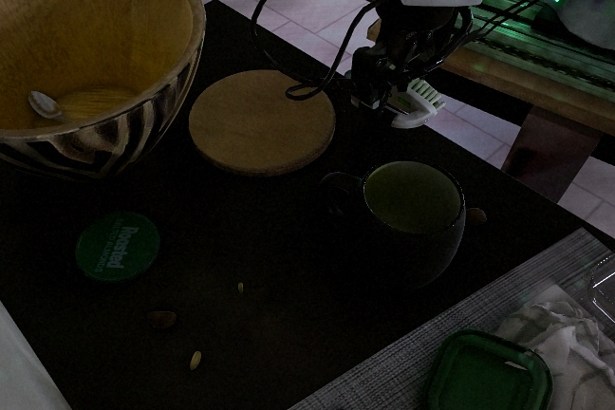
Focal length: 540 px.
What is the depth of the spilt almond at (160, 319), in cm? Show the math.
True span ≈ 2.6 cm
Edge pixels: (148, 319), (175, 319)
Span in the image = 175 − 148 = 27 px
Distance = focal length × true span / span in the image = 540 × 2.6 / 27 = 52.0 cm
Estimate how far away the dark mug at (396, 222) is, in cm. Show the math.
True span ≈ 11.8 cm
Edge pixels: (382, 161), (413, 289)
Span in the image = √((413 − 382)² + (289 − 161)²) = 132 px
Distance = focal length × true span / span in the image = 540 × 11.8 / 132 = 48.3 cm
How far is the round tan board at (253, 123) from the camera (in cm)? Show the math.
True span ≈ 18.1 cm
Edge pixels: (187, 123), (335, 123)
Span in the image = 335 − 187 = 148 px
Distance = focal length × true span / span in the image = 540 × 18.1 / 148 = 66.0 cm
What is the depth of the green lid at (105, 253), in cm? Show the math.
True span ≈ 8.8 cm
Edge pixels: (78, 267), (156, 228)
Span in the image = √((156 − 78)² + (267 − 228)²) = 87 px
Distance = focal length × true span / span in the image = 540 × 8.8 / 87 = 54.6 cm
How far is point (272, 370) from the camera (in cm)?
48.4
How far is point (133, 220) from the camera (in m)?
0.586
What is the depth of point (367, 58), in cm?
51.9
